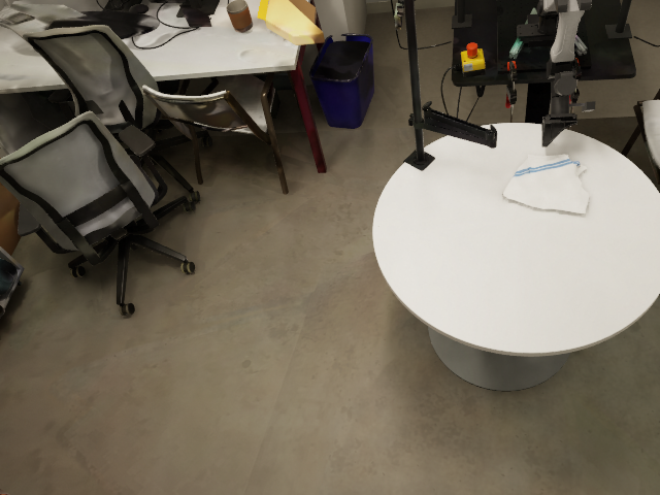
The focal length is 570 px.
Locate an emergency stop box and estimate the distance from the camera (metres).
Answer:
(467, 65), 1.966 metres

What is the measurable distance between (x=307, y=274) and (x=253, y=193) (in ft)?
2.08

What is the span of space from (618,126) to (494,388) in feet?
5.11

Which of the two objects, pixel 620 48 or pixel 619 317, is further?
pixel 620 48

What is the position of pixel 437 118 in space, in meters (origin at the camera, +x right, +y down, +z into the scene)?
(0.341, -0.409, 1.787)

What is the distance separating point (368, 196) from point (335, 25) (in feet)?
3.23

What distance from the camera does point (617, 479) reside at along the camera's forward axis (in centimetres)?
195.6

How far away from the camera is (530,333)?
5.143 ft

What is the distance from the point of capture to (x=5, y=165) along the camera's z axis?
2010mm

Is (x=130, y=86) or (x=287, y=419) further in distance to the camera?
(x=130, y=86)

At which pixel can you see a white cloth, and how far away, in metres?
(537, 184), 1.837 metres

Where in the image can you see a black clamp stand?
(408, 18)

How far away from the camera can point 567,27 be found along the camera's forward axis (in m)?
1.66

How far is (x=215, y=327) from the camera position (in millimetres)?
2595

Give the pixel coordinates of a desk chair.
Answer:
(47,180)

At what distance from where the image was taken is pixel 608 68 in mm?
1894

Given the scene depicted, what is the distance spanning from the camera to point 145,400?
2.44 m

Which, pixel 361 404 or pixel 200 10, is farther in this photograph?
pixel 200 10

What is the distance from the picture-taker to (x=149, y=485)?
2.23 m

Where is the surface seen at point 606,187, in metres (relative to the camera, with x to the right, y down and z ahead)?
(0.883, -0.192, 1.802)

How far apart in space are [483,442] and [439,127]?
1168 millimetres
